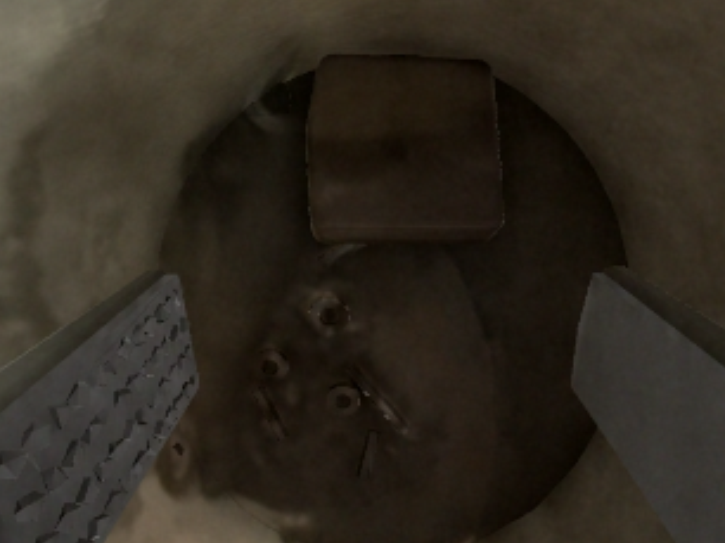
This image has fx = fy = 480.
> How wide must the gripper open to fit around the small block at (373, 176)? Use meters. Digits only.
0.061
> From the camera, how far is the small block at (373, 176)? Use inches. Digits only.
5.9
